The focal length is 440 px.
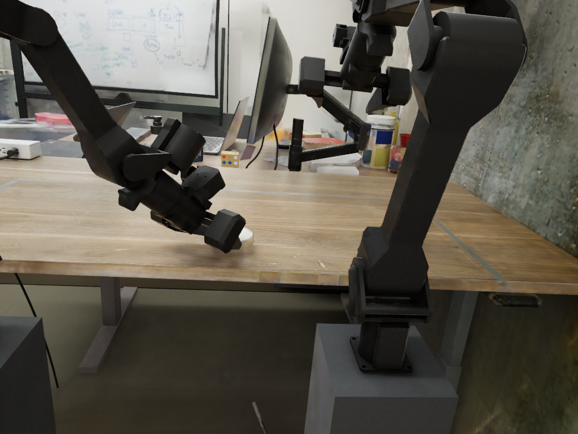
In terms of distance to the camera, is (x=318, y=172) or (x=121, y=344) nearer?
(x=318, y=172)

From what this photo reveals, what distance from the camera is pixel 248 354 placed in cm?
190.0

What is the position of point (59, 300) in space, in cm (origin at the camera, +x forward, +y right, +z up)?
(217.8, -114.0, -41.7)

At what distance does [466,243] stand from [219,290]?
1691mm

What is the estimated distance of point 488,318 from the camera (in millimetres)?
1220

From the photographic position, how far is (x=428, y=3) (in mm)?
356

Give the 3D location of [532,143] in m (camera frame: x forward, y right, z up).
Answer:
(1.078, 0.599, 0.181)

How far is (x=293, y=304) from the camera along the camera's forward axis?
232.5 cm

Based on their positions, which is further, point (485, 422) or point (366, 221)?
point (485, 422)

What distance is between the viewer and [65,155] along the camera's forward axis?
1.467 metres

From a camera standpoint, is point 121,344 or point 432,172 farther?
point 121,344

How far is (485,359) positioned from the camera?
1.223 meters

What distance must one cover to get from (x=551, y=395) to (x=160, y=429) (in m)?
1.186

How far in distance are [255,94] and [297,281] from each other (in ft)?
2.595

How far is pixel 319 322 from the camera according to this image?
85.91 inches

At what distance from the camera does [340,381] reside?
0.497 m

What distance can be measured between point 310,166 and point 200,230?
2.976 ft
